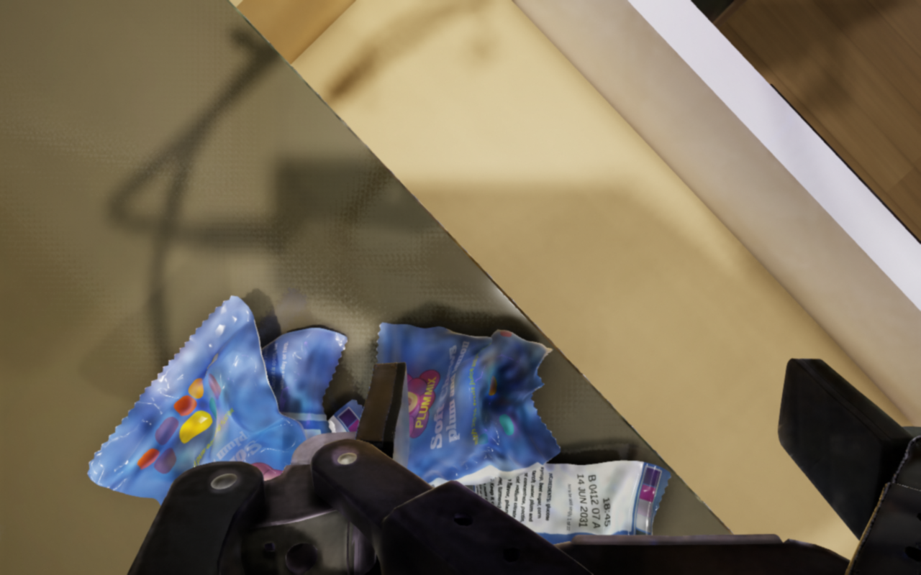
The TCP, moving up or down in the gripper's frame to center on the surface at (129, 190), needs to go 3 centimetres up.
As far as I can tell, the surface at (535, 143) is 41 centimetres from the camera.
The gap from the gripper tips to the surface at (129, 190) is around 18 centimetres.
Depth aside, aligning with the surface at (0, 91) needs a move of 20 centimetres to the left and 6 centimetres up.
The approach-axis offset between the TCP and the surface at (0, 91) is 10 centimetres.
